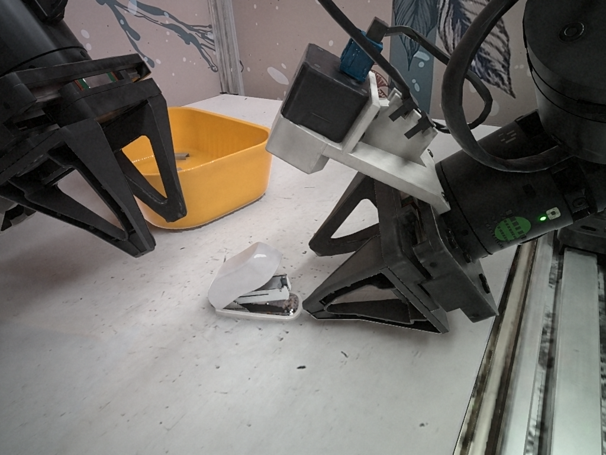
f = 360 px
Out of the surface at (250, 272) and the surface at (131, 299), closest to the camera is the surface at (250, 272).
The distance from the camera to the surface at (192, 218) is 344 mm.
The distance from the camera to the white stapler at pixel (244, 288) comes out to 237 mm.
